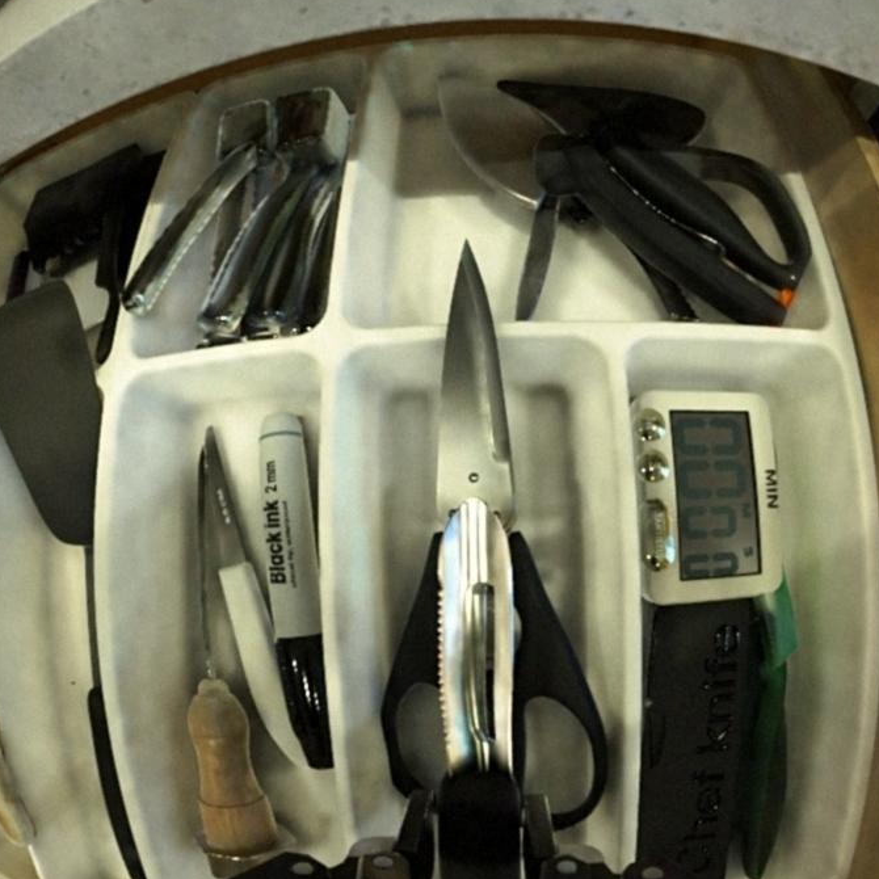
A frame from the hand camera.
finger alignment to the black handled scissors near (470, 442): left 0.3 centimeters, up 12.0 centimeters
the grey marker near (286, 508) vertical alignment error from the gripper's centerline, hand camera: up 10.0 centimeters
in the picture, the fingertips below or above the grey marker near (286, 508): below
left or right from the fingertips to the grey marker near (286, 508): left
